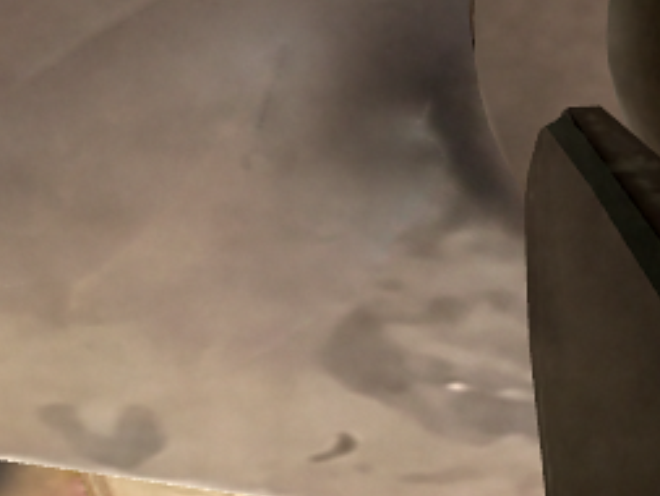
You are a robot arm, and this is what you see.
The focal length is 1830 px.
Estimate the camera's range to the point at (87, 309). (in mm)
approx. 322 mm
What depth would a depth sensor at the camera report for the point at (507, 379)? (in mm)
approx. 338 mm
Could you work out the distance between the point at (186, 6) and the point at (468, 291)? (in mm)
approx. 78 mm
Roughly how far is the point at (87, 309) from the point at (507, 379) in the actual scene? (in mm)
approx. 78 mm
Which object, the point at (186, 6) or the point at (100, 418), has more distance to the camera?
the point at (100, 418)
